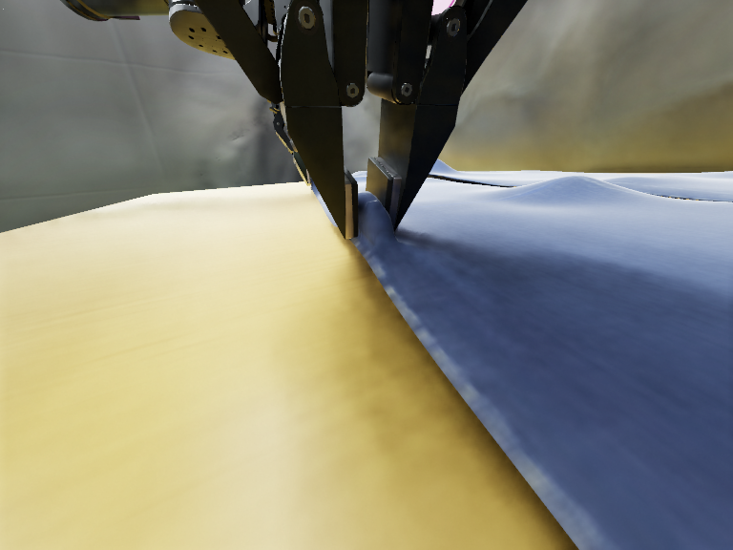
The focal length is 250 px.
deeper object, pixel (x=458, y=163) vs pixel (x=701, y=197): pixel (x=458, y=163)
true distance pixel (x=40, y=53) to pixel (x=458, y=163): 1299 mm
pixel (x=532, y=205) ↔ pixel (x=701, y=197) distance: 111 mm
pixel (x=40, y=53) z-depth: 737 mm
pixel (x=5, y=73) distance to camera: 715 mm
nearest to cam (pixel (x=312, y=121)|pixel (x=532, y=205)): pixel (x=312, y=121)
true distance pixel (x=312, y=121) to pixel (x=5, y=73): 1332 mm
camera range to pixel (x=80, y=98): 800 mm
